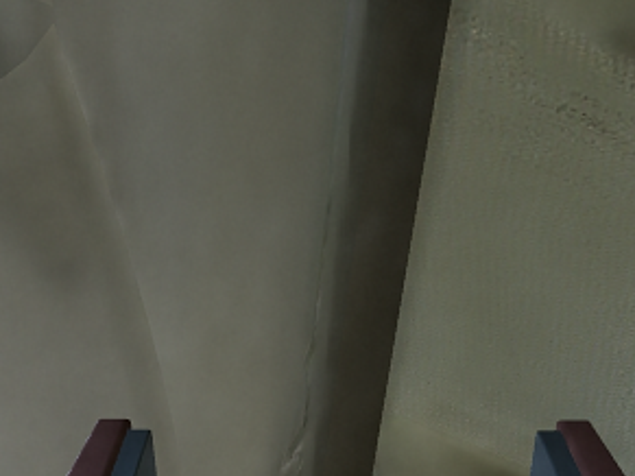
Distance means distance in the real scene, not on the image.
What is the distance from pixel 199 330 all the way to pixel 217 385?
28mm

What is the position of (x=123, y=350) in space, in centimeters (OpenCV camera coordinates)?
(-3.4, 1.9, 13.6)

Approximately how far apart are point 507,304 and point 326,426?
0.157 meters

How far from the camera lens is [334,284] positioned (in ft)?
1.030

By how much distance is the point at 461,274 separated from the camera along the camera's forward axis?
0.786ft

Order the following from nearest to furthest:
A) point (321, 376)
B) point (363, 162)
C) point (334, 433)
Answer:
point (363, 162) < point (321, 376) < point (334, 433)

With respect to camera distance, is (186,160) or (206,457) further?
(206,457)

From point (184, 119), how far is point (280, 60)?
4.7 centimetres

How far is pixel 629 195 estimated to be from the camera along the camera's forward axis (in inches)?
8.24

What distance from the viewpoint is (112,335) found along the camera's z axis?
0.134m

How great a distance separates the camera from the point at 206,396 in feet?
0.727

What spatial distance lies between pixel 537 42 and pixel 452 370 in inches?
4.21

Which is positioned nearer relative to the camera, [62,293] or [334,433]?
[62,293]

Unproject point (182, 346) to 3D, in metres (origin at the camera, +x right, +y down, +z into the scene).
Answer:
(-0.034, 0.027, 0.198)

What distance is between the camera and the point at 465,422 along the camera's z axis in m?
0.264

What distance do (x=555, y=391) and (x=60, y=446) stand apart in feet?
0.533

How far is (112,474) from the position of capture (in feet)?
0.308

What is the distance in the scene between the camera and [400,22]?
29.8 cm

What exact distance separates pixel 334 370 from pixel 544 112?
0.585ft

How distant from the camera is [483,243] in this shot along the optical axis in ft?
0.762

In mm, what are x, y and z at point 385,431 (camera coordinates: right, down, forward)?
(24, 70, 280)

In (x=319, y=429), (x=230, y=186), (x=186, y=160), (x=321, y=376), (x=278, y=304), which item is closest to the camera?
(x=186, y=160)
